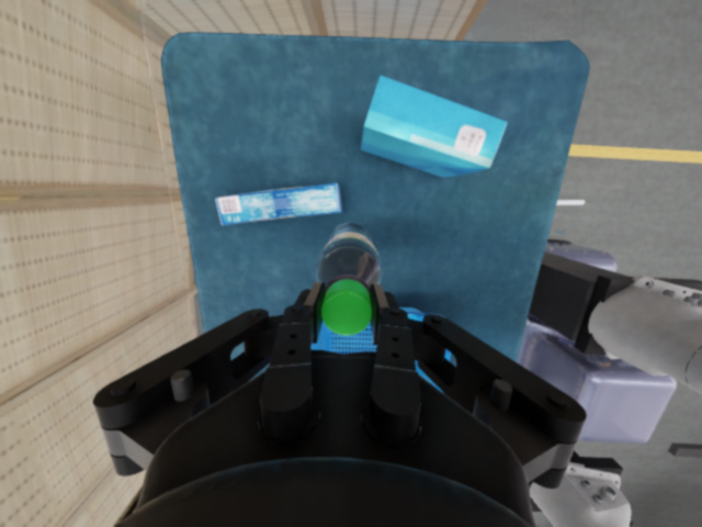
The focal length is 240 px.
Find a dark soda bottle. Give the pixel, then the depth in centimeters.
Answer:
(347, 248), 19.7 centimeters

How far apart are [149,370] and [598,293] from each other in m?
0.71

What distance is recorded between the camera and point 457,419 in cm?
6.1

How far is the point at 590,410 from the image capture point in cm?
55.1

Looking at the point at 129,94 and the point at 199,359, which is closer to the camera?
the point at 199,359

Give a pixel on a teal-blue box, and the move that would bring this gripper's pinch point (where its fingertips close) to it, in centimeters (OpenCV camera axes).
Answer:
[394,113], offset (5.2, -19.4, 11.8)

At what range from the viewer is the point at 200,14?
676 mm

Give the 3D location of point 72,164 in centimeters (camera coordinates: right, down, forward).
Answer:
(-71.5, -25.5, 61.5)

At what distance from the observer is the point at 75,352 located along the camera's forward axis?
712 mm

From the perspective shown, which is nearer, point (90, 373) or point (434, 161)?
point (434, 161)

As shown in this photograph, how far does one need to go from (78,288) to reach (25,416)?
333 millimetres

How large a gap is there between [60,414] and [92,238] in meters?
0.52

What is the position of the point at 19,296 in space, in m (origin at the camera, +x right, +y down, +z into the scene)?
(-0.780, 0.079, 0.562)

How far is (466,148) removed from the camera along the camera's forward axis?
281 millimetres

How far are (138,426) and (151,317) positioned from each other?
3.985 feet

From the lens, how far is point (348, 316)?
0.467 ft

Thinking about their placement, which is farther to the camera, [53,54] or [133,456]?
[53,54]

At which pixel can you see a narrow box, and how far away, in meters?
[329, 199], 0.412 meters

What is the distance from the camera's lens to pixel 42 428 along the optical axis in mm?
650

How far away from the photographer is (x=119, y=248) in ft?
2.59
